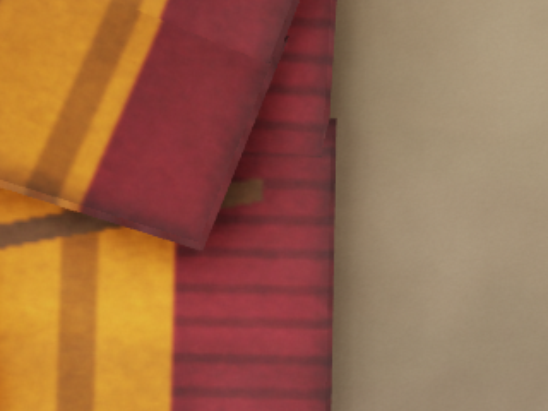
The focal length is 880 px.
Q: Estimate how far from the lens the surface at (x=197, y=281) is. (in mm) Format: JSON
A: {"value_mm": 179}
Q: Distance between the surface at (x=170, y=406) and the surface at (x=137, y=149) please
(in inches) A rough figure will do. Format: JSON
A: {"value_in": 2}
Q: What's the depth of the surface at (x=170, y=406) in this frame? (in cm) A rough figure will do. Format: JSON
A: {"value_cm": 18}
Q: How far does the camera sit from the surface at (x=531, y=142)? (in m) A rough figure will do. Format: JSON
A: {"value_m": 0.18}
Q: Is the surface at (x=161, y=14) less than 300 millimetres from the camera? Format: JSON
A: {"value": true}
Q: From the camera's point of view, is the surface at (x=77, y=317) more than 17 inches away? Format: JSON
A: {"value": false}
